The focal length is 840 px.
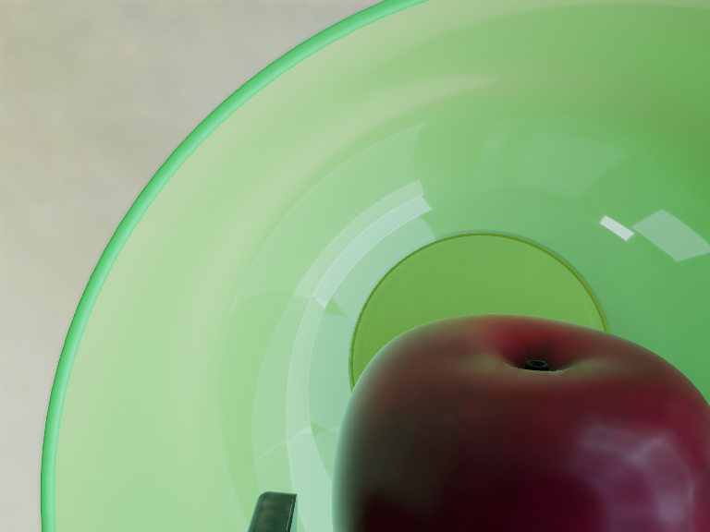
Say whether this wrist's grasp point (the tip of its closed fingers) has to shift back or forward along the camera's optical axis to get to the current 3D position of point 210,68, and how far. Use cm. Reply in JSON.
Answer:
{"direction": "forward", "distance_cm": 3.3}

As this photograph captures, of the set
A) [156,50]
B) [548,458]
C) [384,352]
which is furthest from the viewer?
[156,50]

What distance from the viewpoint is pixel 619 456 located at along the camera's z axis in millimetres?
131

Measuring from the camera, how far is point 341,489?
153 millimetres

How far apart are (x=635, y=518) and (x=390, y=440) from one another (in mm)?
40

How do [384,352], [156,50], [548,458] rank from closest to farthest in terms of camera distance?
[548,458] → [384,352] → [156,50]

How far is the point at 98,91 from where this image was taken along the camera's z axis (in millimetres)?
196

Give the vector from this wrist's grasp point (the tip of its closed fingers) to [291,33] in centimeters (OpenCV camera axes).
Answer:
(-4.6, -10.7, 3.1)

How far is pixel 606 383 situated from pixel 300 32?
0.106 m

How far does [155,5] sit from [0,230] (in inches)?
2.56

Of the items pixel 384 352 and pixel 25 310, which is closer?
pixel 384 352

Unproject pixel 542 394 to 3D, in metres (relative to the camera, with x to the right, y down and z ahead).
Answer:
(0.031, 0.021, 0.137)

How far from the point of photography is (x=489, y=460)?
132 mm

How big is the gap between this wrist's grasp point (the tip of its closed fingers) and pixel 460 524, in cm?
3.7

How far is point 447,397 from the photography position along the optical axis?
0.141 metres

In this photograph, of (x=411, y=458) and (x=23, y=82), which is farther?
(x=23, y=82)

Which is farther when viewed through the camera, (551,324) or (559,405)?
(551,324)

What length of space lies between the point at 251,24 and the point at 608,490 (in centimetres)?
12.7

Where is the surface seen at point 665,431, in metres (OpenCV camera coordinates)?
(0.050, 0.027, 0.136)

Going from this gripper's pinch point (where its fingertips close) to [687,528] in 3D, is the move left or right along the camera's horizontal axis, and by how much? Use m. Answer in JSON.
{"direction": "right", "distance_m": 0.020}

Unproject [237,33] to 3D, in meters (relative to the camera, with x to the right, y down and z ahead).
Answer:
(-0.027, -0.054, 0.194)

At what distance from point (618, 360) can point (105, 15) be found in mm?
135

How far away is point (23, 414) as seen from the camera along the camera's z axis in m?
0.207

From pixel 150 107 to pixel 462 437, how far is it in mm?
110

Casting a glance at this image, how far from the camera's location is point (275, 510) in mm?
139

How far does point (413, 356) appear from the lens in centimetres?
15.5

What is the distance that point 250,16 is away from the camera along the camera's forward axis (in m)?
0.193
